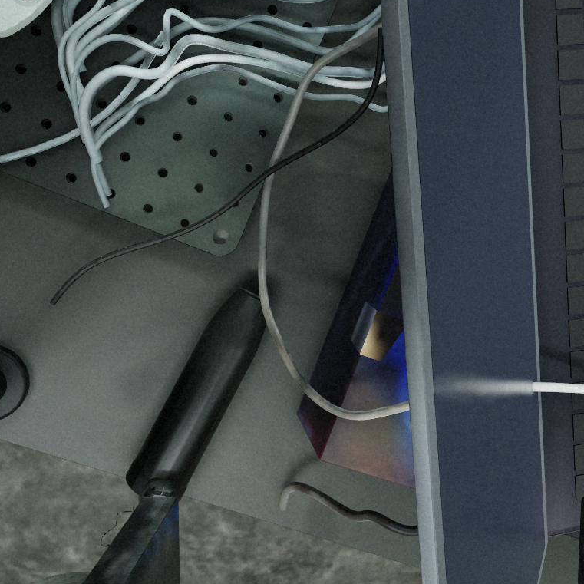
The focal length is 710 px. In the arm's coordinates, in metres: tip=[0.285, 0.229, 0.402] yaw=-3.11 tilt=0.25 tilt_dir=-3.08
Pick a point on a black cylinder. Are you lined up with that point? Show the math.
Black cylinder: pixel (232, 324)
Where the gripper would land: (239, 307)
Offset right in the image ≈ -0.005 m
Offset up in the image ≈ -0.010 m
Image right, in the arm's axes = (cos(yaw), sin(yaw)) = (cos(-3.11), sin(-3.11)) = (-1.000, -0.032)
Image up, in the arm's axes = (-sin(yaw), cos(yaw)) = (0.032, -1.000)
Move = offset right × image right + offset up × image up = -0.005 × (-1.000, -0.032) + (-0.010) × (0.032, -1.000) = (0.005, 0.010) m
New position = tip + move = (0.285, 0.229) + (0.005, 0.010) = (0.290, 0.239) m
Distance to move = √(0.005² + 0.010²) = 0.011 m
Lined up (within 0.02 m)? 0.011 < 0.02, so yes
